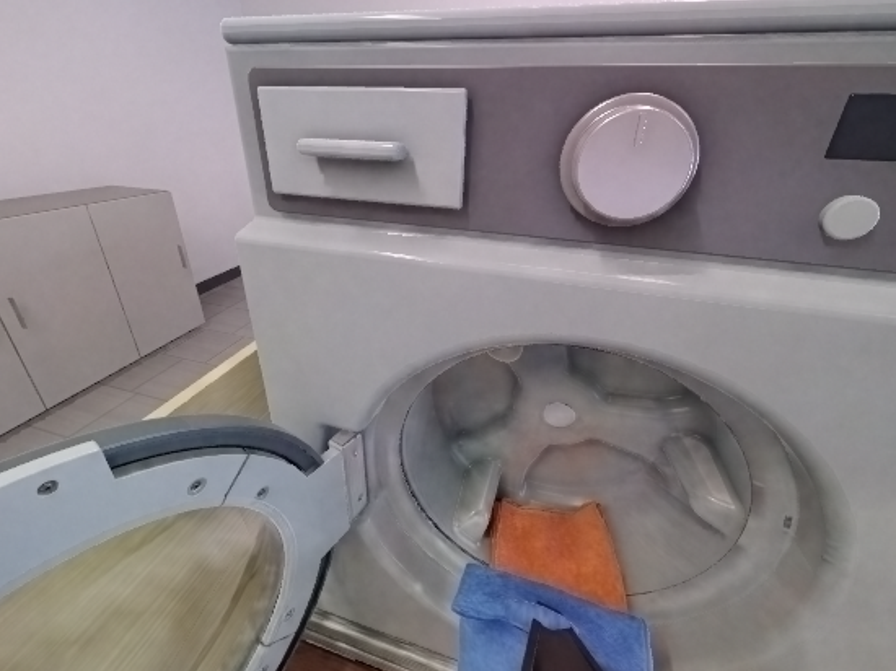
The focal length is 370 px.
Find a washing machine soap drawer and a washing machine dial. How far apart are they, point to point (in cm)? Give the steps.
Washing machine soap drawer: pixel (316, 122), depth ~ 17.3 cm
Washing machine dial: pixel (644, 152), depth ~ 13.1 cm
Gap across the image ~ 13.2 cm
Depth gap = 17.3 - 13.1 = 4.2 cm
Straight-line distance = sqrt(gap across the image**2 + depth gap**2) = sqrt(13.2**2 + 4.2**2) = 13.9 cm
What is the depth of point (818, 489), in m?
0.17
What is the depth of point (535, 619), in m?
0.18
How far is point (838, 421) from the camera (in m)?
0.15
